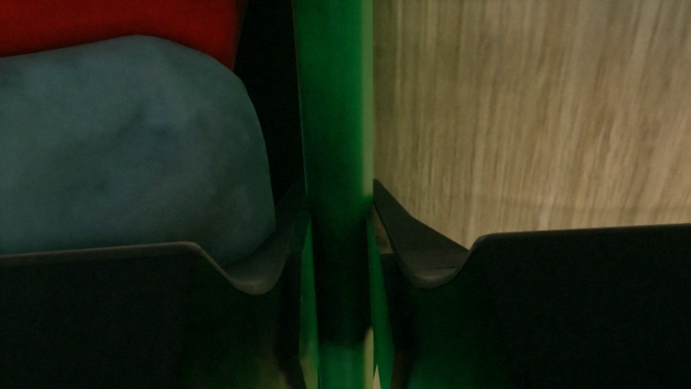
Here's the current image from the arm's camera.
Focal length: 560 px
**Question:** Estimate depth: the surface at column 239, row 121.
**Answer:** 8.6 cm.

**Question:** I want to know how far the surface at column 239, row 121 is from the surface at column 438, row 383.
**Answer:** 4.8 cm.

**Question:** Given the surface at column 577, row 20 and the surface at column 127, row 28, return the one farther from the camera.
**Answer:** The surface at column 577, row 20.

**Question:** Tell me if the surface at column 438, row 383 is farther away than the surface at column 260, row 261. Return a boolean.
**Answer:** False

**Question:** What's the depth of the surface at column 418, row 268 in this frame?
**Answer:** 8.0 cm.

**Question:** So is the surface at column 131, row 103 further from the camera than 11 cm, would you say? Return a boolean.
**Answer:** False

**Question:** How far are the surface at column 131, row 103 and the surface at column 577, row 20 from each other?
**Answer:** 11.6 cm.

